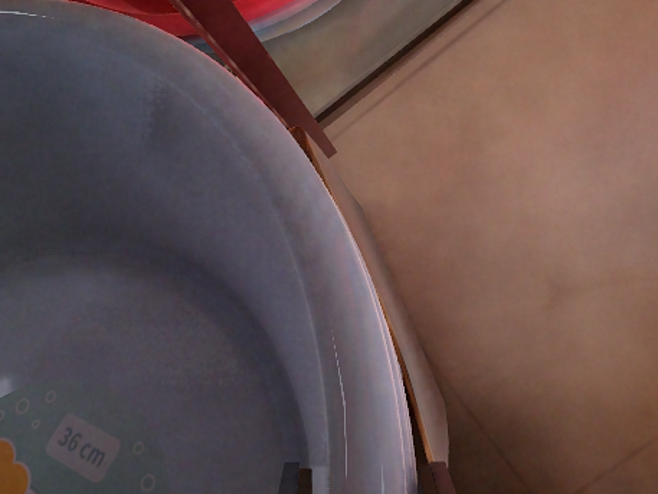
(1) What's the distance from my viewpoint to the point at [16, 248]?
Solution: 0.321 meters.
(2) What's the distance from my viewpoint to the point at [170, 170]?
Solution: 0.241 meters.
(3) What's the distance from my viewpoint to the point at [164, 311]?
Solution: 0.296 meters.
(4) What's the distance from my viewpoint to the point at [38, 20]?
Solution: 0.214 meters.
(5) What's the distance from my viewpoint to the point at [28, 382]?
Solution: 0.296 meters.
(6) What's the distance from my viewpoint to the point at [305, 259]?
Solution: 0.148 meters.
